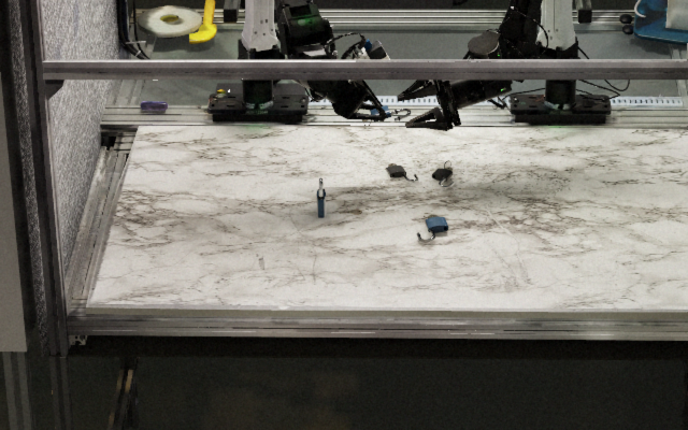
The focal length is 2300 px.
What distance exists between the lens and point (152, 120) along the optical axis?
466.5 cm

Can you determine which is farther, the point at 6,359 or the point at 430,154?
the point at 430,154

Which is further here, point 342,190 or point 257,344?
point 342,190

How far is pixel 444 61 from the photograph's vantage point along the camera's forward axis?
3738 millimetres

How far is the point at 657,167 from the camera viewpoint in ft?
14.597

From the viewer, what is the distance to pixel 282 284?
407.6 cm

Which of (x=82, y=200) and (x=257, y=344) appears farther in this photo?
(x=82, y=200)

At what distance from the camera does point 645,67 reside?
3.727m

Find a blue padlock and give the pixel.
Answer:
(436, 221)

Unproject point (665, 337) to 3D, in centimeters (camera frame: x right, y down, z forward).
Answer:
(55.7, 21.1, 397.4)

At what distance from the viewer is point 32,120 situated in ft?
12.506

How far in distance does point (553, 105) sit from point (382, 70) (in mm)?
926

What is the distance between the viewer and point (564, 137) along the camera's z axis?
456.6 centimetres

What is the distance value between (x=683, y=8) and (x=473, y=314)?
1.234 m

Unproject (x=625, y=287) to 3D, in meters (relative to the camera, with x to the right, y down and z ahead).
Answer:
(0.495, 0.128, 4.049)

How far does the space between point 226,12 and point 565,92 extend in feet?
2.875

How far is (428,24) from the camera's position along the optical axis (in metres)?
5.061

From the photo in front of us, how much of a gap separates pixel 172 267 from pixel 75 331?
22.9 centimetres

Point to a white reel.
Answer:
[166, 18]
